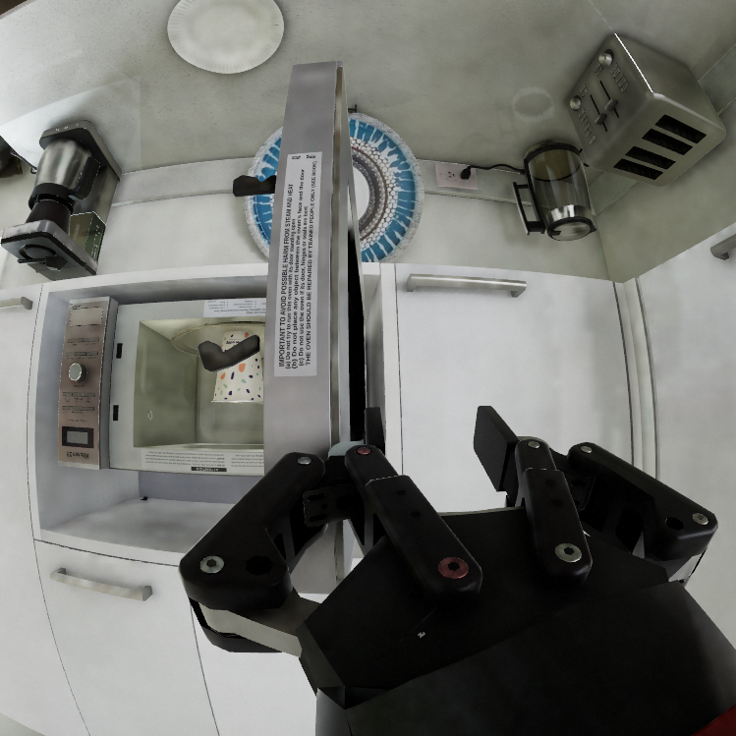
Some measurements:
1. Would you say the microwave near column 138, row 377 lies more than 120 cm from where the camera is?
no
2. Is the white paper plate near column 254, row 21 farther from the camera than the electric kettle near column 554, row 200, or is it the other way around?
the electric kettle
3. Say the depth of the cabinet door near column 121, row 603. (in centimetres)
about 41.3 cm
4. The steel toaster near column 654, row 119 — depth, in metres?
about 0.474 m
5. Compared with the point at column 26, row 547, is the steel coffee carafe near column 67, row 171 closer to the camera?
no
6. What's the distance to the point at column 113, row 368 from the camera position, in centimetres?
about 51.0 cm
